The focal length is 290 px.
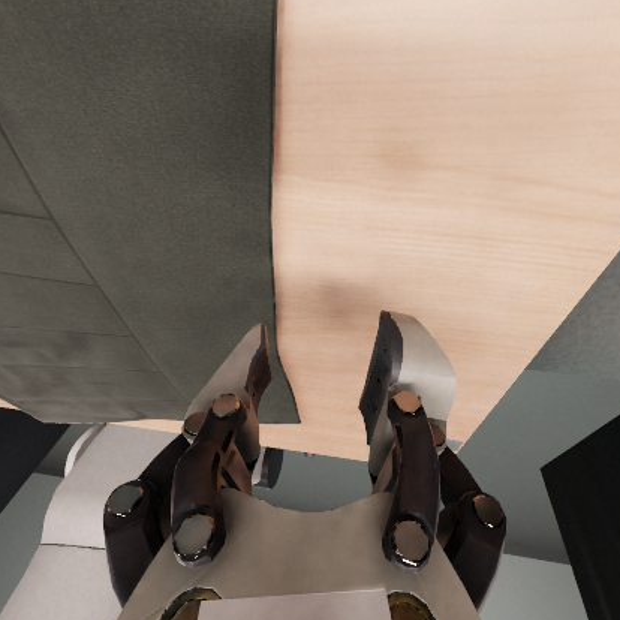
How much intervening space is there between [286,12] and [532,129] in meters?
0.095

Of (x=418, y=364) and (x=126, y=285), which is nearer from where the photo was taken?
(x=418, y=364)

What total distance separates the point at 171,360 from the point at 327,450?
0.204m

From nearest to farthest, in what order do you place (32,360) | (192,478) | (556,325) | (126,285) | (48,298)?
(192,478)
(556,325)
(126,285)
(48,298)
(32,360)

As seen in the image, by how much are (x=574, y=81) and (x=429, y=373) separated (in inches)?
4.40

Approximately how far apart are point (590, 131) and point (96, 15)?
179 mm

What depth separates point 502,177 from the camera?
125 millimetres

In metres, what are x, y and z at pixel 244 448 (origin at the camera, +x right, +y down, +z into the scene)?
(-0.020, 0.048, 0.091)

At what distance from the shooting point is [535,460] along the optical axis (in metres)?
1.344

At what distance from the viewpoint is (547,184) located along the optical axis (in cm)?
12.3

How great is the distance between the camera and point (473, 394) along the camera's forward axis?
21.2cm

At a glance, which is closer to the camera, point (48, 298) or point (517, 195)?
point (517, 195)

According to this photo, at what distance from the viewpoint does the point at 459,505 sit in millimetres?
68

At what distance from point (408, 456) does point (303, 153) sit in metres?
0.127

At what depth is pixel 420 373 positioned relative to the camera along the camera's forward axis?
0.262ft

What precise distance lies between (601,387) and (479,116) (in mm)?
1372

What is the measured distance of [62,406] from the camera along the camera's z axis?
0.376m

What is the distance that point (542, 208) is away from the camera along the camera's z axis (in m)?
0.128

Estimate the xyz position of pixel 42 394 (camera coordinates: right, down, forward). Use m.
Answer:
(-0.312, 0.113, 0.359)

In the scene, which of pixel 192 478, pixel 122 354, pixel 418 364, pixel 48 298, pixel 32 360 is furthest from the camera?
pixel 32 360

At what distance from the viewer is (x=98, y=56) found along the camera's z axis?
13.1 centimetres

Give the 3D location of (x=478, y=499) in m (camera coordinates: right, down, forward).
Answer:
(0.045, 0.051, 0.065)

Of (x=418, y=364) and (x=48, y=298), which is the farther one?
(x=48, y=298)
